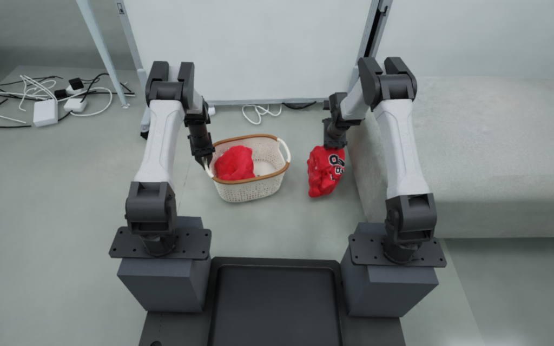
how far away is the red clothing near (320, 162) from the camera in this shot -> 1.12 meters
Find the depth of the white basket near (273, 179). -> 1.14 meters
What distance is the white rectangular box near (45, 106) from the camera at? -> 1.47 meters
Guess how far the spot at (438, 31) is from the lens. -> 1.34 meters
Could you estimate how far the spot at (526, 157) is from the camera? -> 0.88 meters
